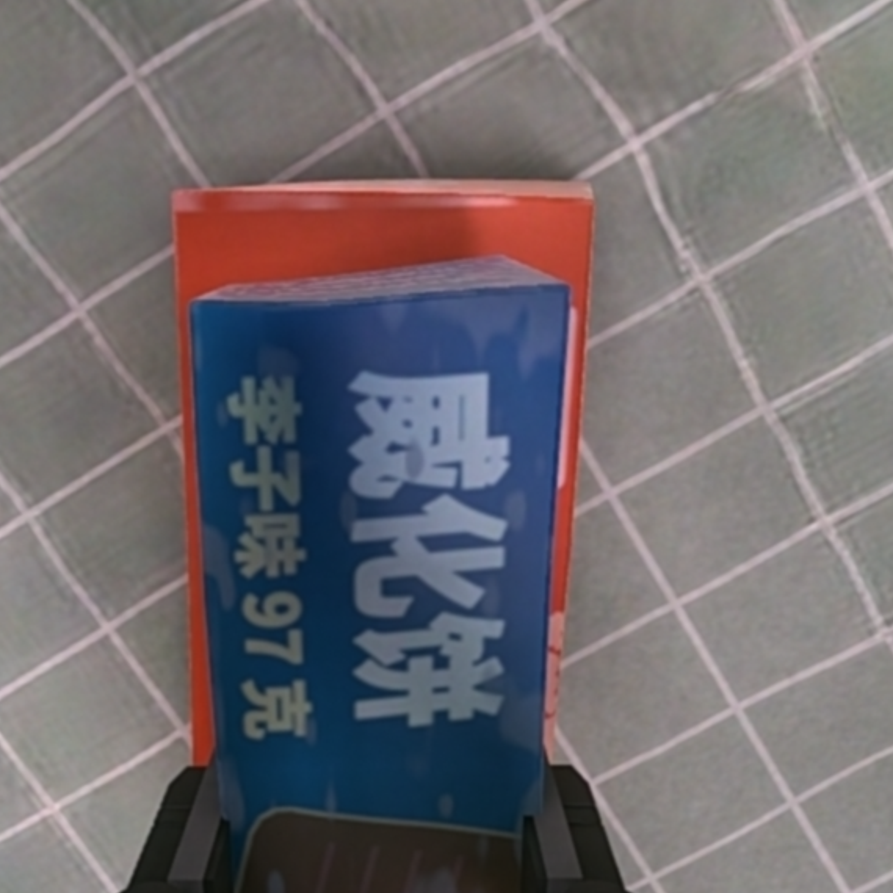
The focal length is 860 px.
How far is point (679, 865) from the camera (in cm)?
25.9
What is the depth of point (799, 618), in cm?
24.1
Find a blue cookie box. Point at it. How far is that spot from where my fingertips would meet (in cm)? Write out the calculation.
Where the fingertips would meet: pixel (379, 794), depth ~ 15.7 cm
Blue cookie box: pixel (350, 650), depth ~ 12.8 cm
Ahead = object depth - fingertip depth = 12.8 - 15.7 = -2.9 cm
Right of the fingertips ~ -0.4 cm
Down from the fingertips ~ -3.4 cm
Total distance = sqrt(ahead**2 + right**2 + down**2) = sqrt((-2.9)**2 + (-0.4)**2 + (-3.4)**2) = 4.5 cm
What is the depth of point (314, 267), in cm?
17.6
